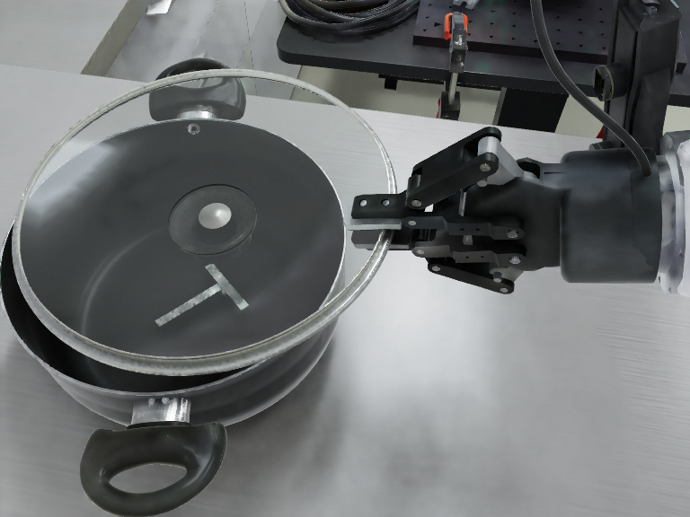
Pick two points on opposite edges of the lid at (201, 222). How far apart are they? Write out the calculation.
Actual span ~ 24.5 cm
Opposite edges: (18, 284), (390, 160)
Span in the image = sqrt((390 - 18)**2 + (284 - 160)**2) = 392 px
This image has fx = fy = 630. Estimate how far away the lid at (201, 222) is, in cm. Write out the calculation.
Depth = focal length * actual span / span in the image = 630 * 24.5 / 392 = 39.4 cm
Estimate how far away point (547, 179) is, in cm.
32.3
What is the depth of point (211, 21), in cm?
118.0
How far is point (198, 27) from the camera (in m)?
1.124
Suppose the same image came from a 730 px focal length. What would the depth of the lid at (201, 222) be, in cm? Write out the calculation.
Depth = focal length * actual span / span in the image = 730 * 24.5 / 392 = 45.6 cm
